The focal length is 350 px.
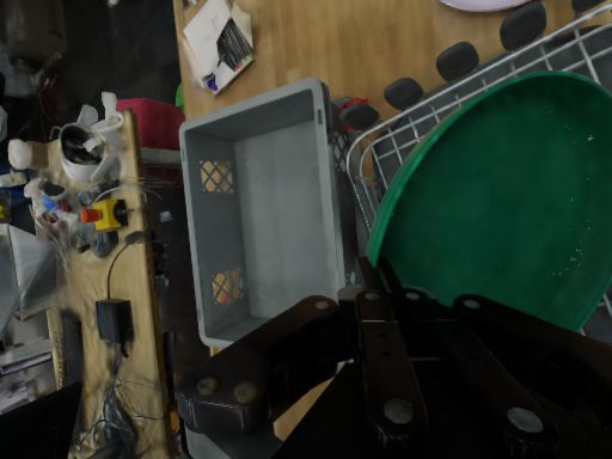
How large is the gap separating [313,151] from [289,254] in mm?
193

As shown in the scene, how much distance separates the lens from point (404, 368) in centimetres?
8.2

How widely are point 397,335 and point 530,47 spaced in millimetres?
357

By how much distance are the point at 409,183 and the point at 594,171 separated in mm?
135

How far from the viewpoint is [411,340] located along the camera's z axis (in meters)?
0.112

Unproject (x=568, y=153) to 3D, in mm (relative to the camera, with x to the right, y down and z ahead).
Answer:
(155, -45, 205)

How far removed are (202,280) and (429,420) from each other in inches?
23.13

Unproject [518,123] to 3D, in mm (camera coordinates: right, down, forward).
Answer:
(113, -56, 185)

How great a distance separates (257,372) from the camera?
0.087m

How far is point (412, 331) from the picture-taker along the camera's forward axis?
0.111m

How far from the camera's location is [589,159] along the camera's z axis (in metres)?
0.211

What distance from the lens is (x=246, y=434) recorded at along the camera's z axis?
79mm

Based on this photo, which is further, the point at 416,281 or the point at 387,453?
the point at 416,281

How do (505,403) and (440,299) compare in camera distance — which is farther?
(440,299)

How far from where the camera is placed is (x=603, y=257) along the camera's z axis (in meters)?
0.227

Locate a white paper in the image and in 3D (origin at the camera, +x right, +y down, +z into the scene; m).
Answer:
[195,31], at (-0.229, -0.409, 0.717)

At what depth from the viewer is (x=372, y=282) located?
14.0cm

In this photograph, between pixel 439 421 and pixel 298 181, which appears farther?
pixel 298 181
